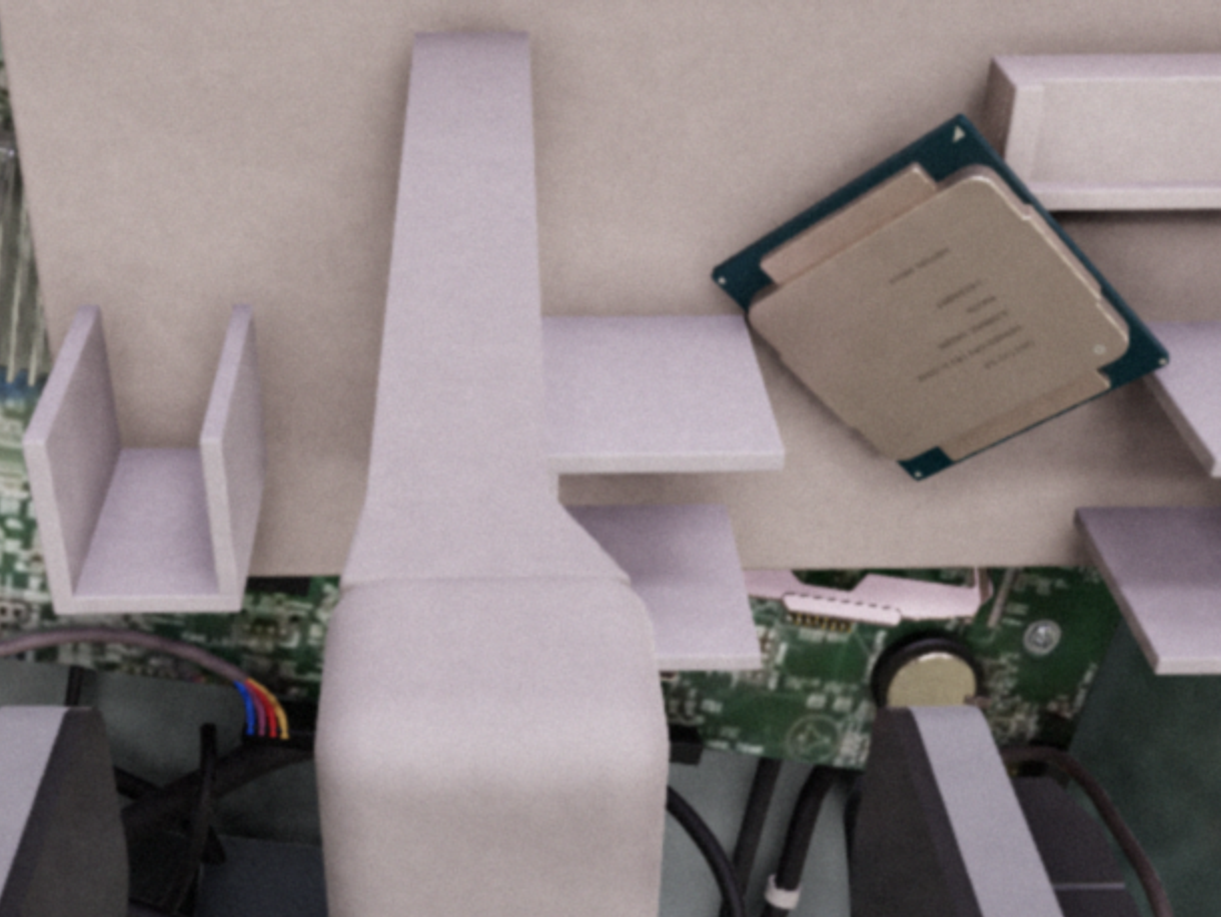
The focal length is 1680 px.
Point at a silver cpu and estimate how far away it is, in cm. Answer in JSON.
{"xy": [949, 239], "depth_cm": 23.7}
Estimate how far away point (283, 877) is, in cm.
36.3
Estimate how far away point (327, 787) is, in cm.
12.1
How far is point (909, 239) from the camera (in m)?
0.238
